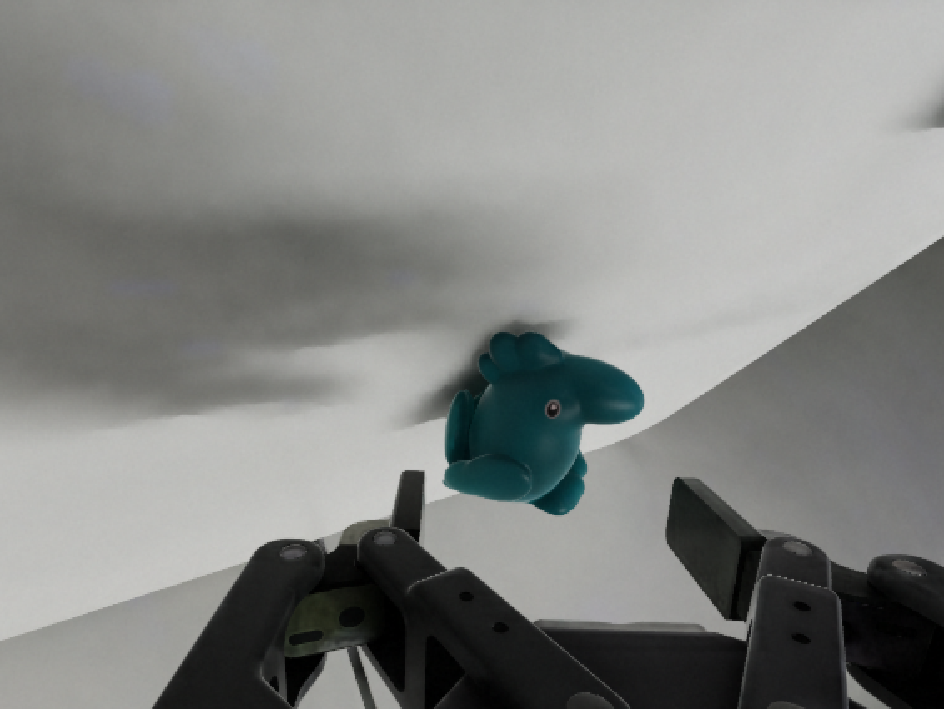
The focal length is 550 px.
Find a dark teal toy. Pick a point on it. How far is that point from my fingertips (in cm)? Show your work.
Where the fingertips would meet: at (541, 491), depth: about 16.8 cm
Dark teal toy: at (526, 412), depth: about 18.3 cm
Ahead = object depth - fingertip depth = 18.3 - 16.8 = 1.5 cm
Right of the fingertips: about -0.2 cm
Down from the fingertips: about -2.4 cm
Straight-line distance = sqrt(ahead^2 + right^2 + down^2) = sqrt(1.5^2 + (-0.2)^2 + (-2.4)^2) = 2.8 cm
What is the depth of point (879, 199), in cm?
20.9
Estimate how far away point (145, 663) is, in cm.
31.8
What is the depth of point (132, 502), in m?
0.198
